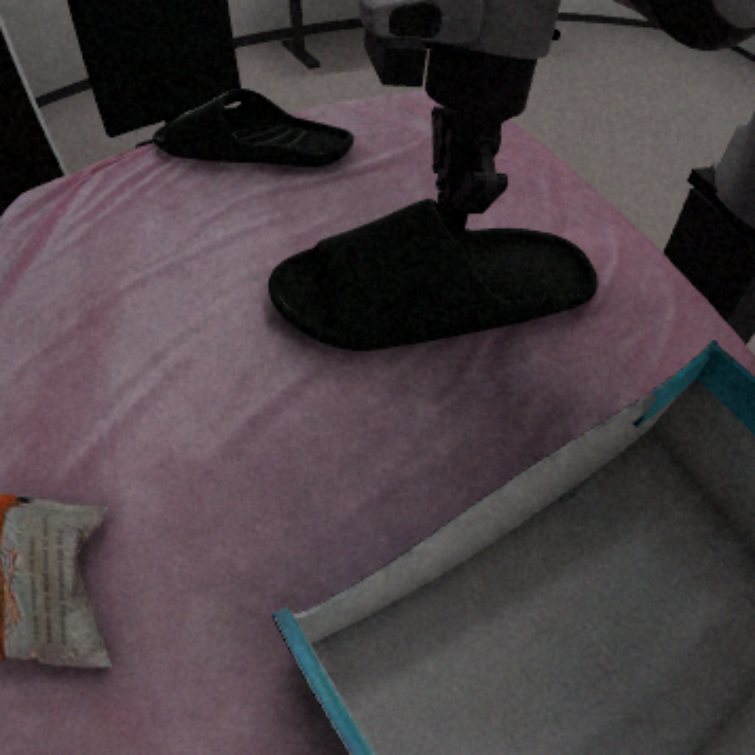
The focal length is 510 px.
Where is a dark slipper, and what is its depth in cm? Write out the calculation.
Pixel: (392, 265)
Opposite edges: (417, 201), (443, 338)
Apparent size = √((443 - 417)² + (338 - 201)²) = 139 px
True size ≈ 10.6 cm
Depth = focal length · true size / apparent size = 510 · 10.6 / 139 = 38.9 cm
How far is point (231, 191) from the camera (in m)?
0.522
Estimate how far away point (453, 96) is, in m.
0.302
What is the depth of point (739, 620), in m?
0.223
